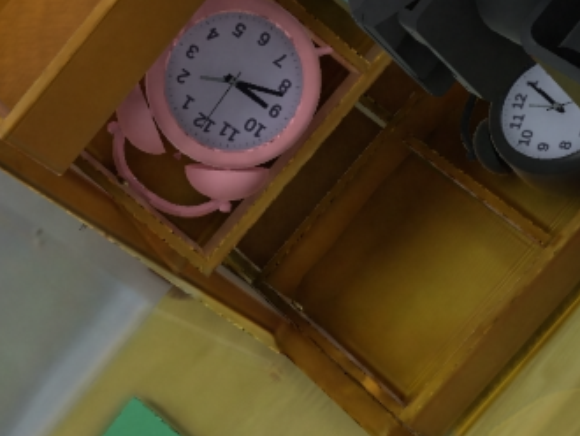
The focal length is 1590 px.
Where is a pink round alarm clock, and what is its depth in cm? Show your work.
Location: (255, 69)
Edge pixels: (146, 200), (295, 18)
Size in pixels = √((295 - 146)² + (200 - 18)²) = 235 px
Physical size ≈ 12.4 cm
Distance from the camera = focal length × physical size / size in pixels = 1590 × 12.4 / 235 = 83.9 cm
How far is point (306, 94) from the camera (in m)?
0.82
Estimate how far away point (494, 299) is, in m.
0.96
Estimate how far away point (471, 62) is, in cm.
67.4
